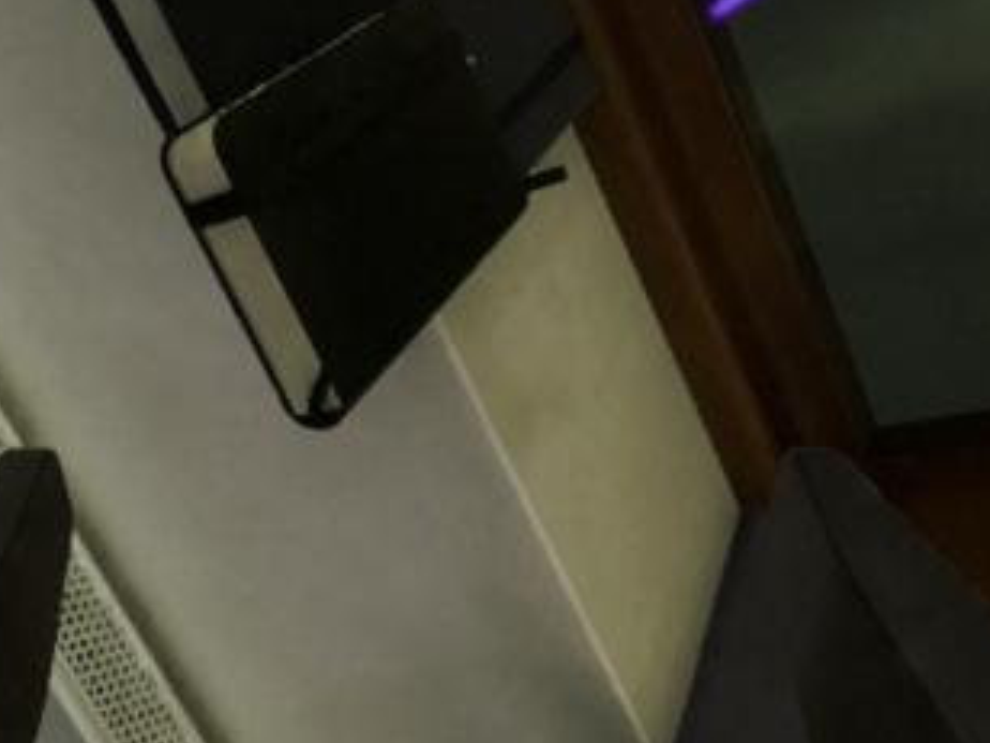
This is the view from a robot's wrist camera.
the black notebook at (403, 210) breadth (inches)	2.6
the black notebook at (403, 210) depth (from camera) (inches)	10.9
